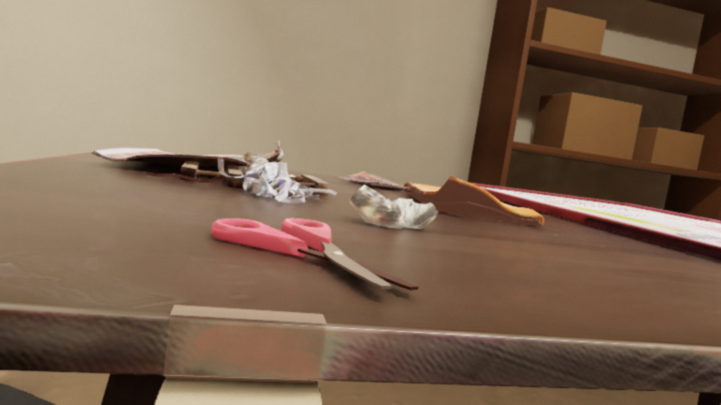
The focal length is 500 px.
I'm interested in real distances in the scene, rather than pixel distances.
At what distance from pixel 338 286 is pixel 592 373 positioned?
0.103m

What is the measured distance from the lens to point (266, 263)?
0.762 ft

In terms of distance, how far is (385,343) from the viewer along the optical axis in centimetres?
16.9

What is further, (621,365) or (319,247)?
(319,247)

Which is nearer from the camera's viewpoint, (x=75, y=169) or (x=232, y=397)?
(x=232, y=397)

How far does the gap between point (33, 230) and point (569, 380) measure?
24.0cm

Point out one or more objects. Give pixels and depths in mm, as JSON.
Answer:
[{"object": "framed price sign board", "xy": [689, 232], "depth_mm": 593}, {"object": "pink handled scissors", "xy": [321, 237], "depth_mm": 272}, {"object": "uncut flyer sheet", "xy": [119, 152], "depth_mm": 617}, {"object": "folded orange cloth", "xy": [450, 193], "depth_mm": 567}]

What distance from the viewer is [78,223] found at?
260 millimetres

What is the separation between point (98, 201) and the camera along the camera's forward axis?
1.093 feet

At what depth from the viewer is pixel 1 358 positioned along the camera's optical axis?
5.66 inches

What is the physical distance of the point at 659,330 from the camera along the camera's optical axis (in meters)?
0.215

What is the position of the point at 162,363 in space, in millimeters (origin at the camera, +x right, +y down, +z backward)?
(-60, 49, -154)

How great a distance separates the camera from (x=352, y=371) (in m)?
0.168

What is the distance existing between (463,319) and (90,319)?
0.127 m

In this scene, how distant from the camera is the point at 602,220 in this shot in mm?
637

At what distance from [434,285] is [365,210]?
0.556ft

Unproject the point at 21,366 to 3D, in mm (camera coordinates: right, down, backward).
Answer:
(-98, 47, -145)

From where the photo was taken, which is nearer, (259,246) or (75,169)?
(259,246)
